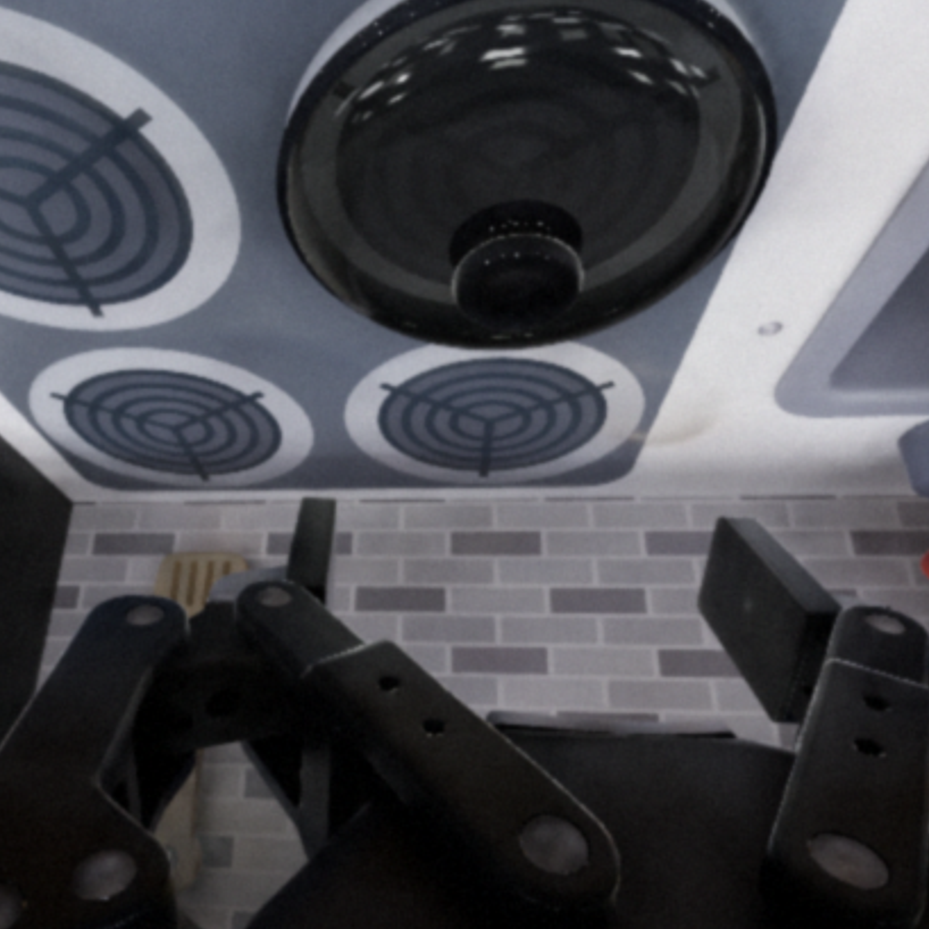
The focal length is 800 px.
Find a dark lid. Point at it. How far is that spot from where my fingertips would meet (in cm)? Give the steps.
Where the fingertips would meet: at (512, 529), depth ≈ 17.0 cm
Dark lid: at (534, 135), depth ≈ 16.7 cm
Ahead = object depth - fingertip depth = 16.7 - 17.0 = -0.3 cm
Right of the fingertips ≈ 0.4 cm
Down from the fingertips ≈ -8.3 cm
Total distance = sqrt(ahead^2 + right^2 + down^2) = sqrt((-0.3)^2 + 0.4^2 + (-8.3)^2) = 8.3 cm
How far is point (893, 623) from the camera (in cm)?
11.6
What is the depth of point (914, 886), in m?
0.069
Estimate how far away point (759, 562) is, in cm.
14.0
